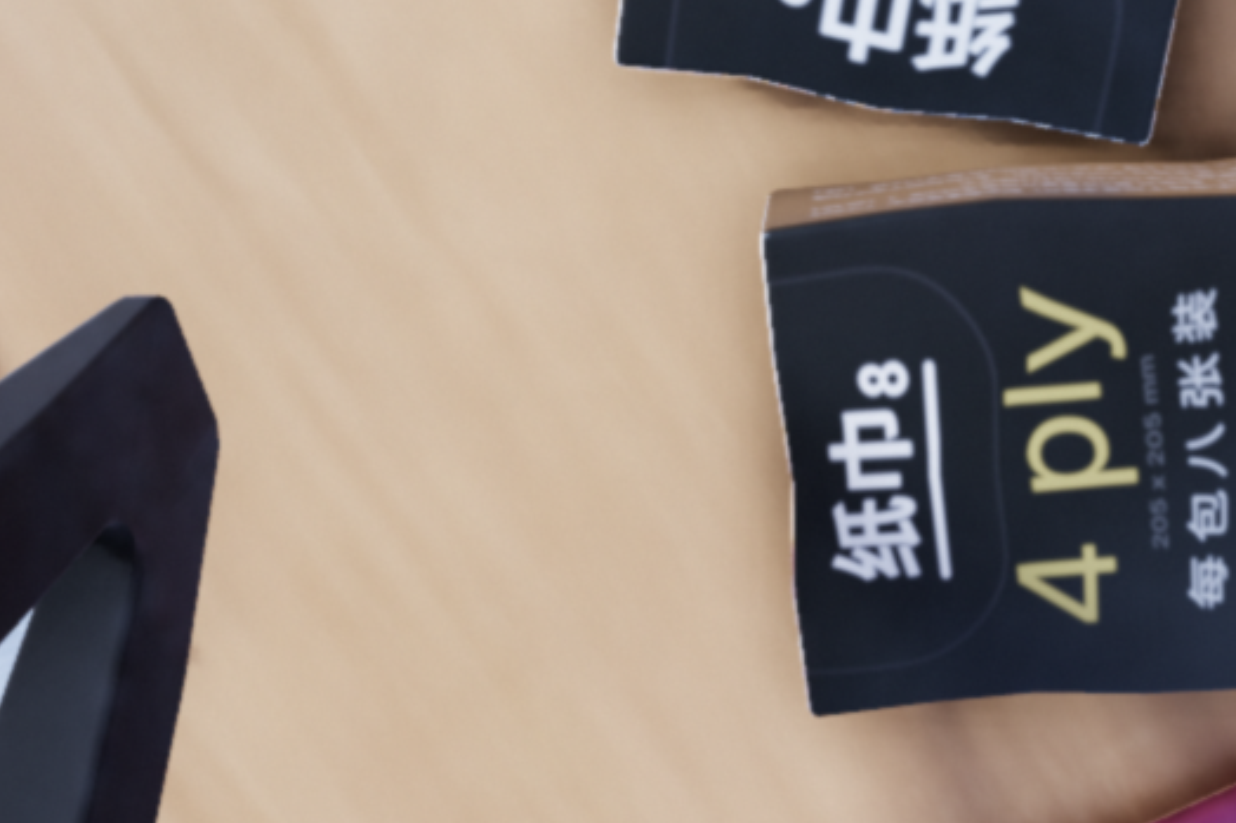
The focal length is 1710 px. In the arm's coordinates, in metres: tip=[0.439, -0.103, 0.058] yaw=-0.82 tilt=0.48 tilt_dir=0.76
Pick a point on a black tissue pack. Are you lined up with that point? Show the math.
Black tissue pack: pixel (1194, 340)
Going straight down, the gripper lands at: (863, 220)
Offset right in the image ≈ 0.028 m
Offset up in the image ≈ -0.011 m
Image right, in the arm's axes = (cos(yaw), sin(yaw)) = (cos(-0.82), sin(-0.82)) = (0.682, -0.731)
Image up, in the arm's axes = (-sin(yaw), cos(yaw)) = (0.731, 0.682)
Move = offset right * image right + offset up * image up = 0.028 * (0.682, -0.731) + (-0.011) * (0.731, 0.682) = (0.011, -0.028) m
Goal = tip + move = (0.439, -0.103) + (0.011, -0.028) = (0.450, -0.131) m
Length of the move = sqrt(0.011^2 + (-0.028)^2) = 0.030 m
Lined up (within 0.02 m)? 0.030 >= 0.02, so no
